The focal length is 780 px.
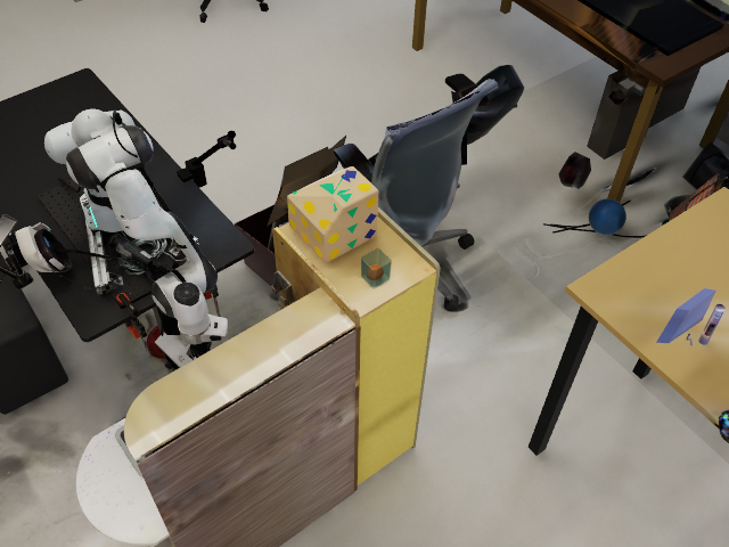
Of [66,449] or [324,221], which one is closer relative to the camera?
[324,221]

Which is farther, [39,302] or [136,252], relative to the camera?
[39,302]

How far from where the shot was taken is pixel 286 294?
2255 mm

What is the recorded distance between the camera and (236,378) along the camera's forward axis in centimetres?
188.1

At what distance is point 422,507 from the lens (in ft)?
8.90

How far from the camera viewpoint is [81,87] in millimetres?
3047

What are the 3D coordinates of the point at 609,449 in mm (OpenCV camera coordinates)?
(900, 645, 2866)

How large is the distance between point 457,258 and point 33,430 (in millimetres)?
1842

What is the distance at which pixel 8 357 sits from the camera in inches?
107.19

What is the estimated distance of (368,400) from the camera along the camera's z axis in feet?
7.66

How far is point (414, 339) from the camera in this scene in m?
2.26

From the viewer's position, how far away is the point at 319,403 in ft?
6.98

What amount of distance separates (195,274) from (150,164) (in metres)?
0.82

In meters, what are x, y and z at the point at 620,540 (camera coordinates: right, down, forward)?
(0.867, 0.905, 2.648)

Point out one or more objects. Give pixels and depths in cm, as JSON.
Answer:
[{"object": "patterned cube", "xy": [325, 226], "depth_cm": 200.0}, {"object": "glass", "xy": [376, 254], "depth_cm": 204.5}, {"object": "blue ball", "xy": [613, 217], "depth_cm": 343.1}]

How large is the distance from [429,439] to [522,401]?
39.7 centimetres

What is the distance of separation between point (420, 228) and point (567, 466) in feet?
3.32

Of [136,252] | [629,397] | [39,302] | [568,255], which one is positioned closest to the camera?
[136,252]
